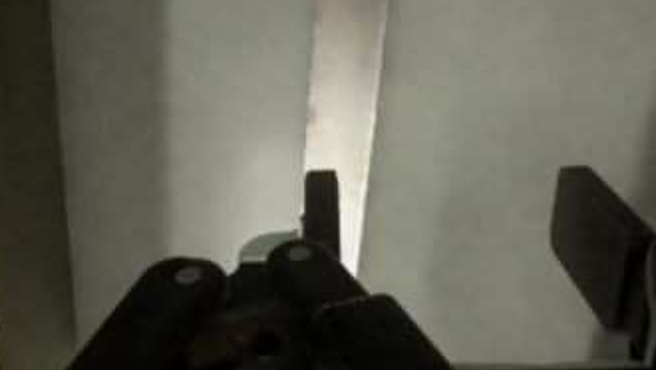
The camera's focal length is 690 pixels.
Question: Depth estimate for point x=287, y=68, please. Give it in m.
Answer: 0.250 metres

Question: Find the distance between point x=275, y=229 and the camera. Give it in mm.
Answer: 277 millimetres

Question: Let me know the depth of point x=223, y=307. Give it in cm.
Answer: 11.3 centimetres

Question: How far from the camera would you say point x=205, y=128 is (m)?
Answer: 0.258 metres

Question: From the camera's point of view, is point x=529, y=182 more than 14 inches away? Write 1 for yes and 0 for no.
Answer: 0

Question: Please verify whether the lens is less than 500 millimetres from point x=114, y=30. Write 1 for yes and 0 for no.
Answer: 1

